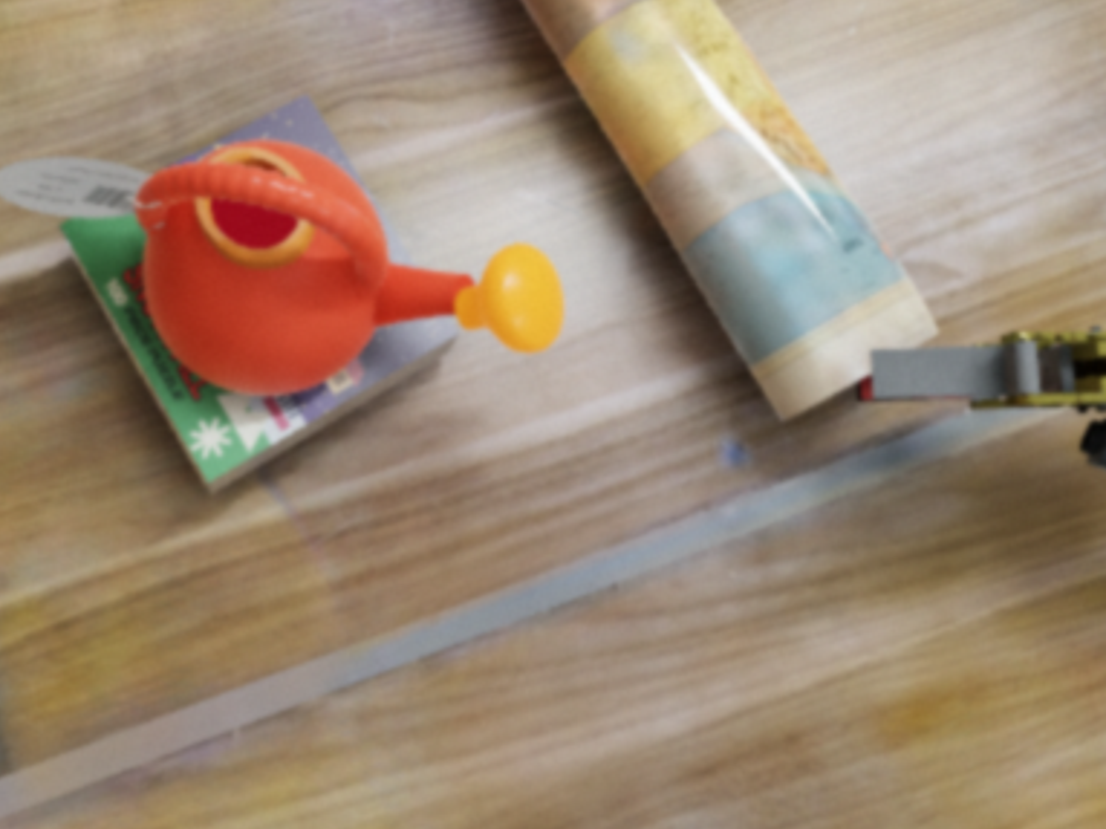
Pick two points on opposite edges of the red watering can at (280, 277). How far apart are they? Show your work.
True size ≈ 12.5 cm
Endpoints: (269, 142), (290, 392)
Size in the image = √((290 - 269)² + (392 - 142)²) = 251 px
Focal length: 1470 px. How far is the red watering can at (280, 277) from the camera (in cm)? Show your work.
Depth = focal length · true size / size in the image = 1470 · 12.5 / 251 = 73.2 cm
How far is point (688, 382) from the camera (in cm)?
82.3
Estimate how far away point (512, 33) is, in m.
0.88
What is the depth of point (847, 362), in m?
0.74
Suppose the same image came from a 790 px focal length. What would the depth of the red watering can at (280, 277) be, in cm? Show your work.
Depth = focal length · true size / size in the image = 790 · 12.5 / 251 = 39.3 cm
